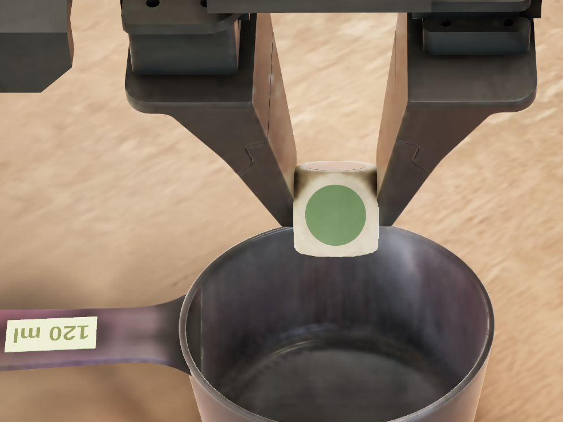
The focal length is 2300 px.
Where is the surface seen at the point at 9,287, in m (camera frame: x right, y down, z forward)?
(-0.081, 0.023, 0.685)

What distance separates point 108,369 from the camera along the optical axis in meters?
0.66

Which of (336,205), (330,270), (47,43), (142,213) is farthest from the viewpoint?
(142,213)

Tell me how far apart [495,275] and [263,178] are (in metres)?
0.15

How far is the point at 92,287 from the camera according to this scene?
684 millimetres

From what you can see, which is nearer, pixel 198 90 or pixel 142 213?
pixel 198 90

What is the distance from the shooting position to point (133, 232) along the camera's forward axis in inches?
27.62

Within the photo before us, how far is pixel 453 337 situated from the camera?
2.095ft

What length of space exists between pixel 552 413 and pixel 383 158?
0.12m

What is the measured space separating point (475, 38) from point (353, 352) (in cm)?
16.2

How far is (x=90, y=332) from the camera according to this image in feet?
2.01

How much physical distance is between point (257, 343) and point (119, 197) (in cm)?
8.5

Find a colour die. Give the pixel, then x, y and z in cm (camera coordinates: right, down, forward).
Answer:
(327,201), at (1.1, -0.2, 56.3)

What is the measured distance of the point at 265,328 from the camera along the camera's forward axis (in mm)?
653

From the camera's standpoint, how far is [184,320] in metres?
0.61

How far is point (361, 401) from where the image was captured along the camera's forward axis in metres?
0.64

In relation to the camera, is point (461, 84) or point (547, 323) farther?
point (547, 323)

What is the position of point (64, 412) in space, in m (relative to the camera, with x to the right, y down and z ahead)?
(-0.061, 0.056, 0.645)
